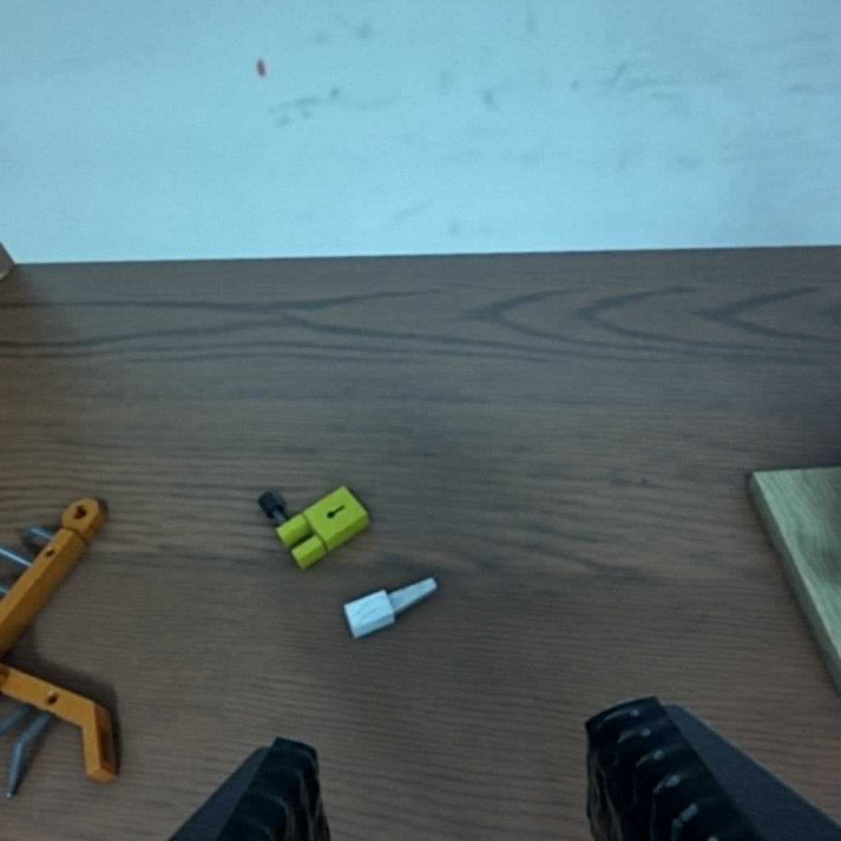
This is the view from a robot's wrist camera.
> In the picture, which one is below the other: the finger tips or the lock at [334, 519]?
the finger tips
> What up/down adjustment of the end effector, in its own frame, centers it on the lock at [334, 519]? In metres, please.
0.136 metres down
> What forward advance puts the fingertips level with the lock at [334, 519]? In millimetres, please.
319 millimetres
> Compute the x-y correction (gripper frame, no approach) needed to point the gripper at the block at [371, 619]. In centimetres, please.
4.2 centimetres to the left, then 16.9 centimetres down
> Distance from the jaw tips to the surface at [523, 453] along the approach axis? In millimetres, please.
375 millimetres
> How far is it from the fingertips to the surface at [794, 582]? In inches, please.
14.7 inches
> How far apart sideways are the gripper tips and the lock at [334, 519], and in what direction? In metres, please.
0.073 metres to the left
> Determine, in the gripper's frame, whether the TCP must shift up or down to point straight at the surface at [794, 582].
down
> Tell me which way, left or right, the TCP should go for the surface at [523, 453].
right
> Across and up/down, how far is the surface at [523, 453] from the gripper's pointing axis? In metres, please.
0.061 metres to the right, then 0.108 metres down
